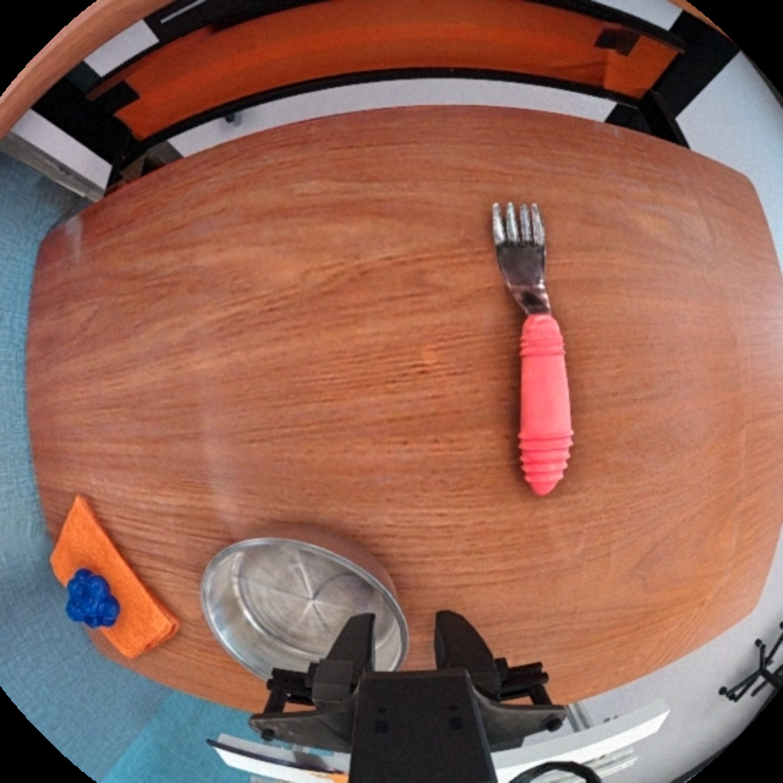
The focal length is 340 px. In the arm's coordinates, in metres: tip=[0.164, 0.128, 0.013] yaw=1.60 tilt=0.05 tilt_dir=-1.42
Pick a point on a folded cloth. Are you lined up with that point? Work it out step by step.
Folded cloth: pixel (152, 629)
Going straight down, the gripper lands at: (405, 606)
Offset right in the picture ~ -0.167 m
Offset up in the picture ~ -0.051 m
Picture right, in the arm's axes = (cos(yaw), sin(yaw)) = (cos(1.60), sin(1.60)) = (-0.029, 1.000)
Picture up, in the arm's axes = (-sin(yaw), cos(yaw)) = (-1.000, -0.029)
Move = offset right * picture right + offset up * picture up = -0.167 * (-0.029, 1.000) + (-0.051) * (-1.000, -0.029) = (0.056, -0.166) m
Goal = tip + move = (0.164, 0.128) + (0.056, -0.166) = (0.220, -0.038) m
Distance to move = sqrt(0.056**2 + (-0.166)**2) = 0.175 m
Lined up (within 0.02 m)? 0.175 >= 0.02, so no
